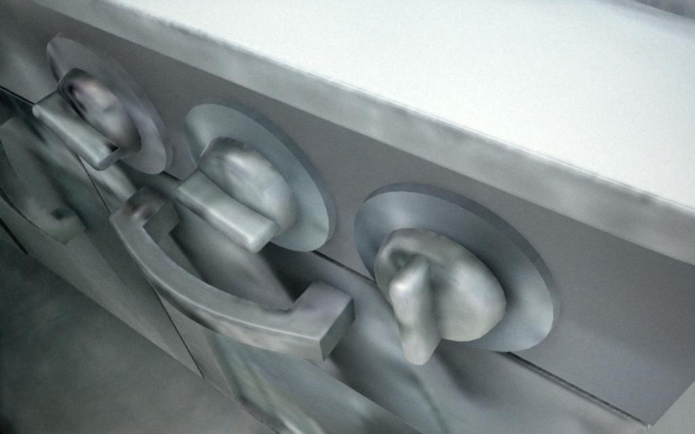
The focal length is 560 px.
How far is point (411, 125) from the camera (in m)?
0.113
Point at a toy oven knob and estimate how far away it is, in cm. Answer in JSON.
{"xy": [444, 288], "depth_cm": 14.0}
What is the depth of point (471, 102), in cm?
11.0
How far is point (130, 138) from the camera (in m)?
0.205
